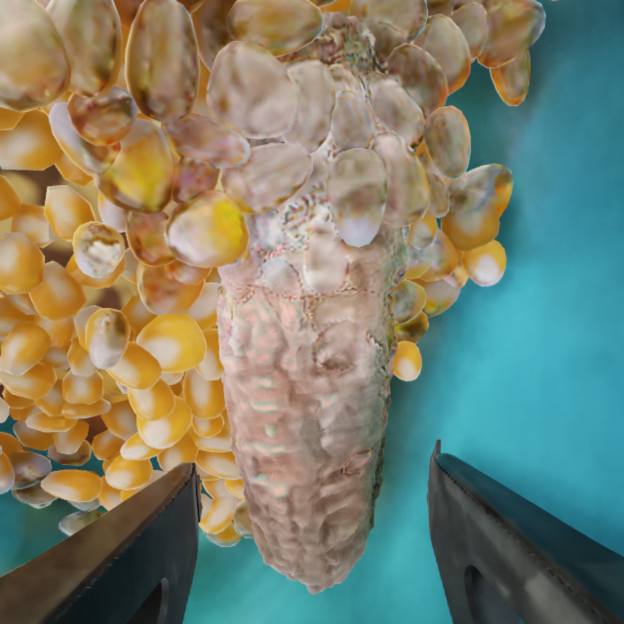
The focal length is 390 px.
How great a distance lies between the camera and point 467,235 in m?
0.079

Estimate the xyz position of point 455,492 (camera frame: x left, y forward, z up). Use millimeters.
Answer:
(-23, 62, -28)

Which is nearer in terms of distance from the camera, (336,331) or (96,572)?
(96,572)

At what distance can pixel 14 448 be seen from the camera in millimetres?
80

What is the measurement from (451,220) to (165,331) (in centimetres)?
5.8

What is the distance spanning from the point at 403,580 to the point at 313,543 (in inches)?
1.24

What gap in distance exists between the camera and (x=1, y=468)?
0.071m

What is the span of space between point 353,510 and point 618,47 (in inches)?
3.63

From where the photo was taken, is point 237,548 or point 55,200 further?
point 237,548

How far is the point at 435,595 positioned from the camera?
3.30 inches

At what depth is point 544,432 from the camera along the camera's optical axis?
7.6 cm

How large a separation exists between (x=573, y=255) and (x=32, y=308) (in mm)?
95

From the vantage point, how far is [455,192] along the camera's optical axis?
79mm

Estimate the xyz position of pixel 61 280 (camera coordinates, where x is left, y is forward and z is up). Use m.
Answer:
(0.038, 0.060, 0.005)

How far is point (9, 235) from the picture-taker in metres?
0.058

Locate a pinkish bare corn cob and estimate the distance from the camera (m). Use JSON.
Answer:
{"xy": [283, 422], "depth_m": 0.065}

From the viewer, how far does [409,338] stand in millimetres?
77

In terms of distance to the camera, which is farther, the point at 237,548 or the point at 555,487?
the point at 237,548
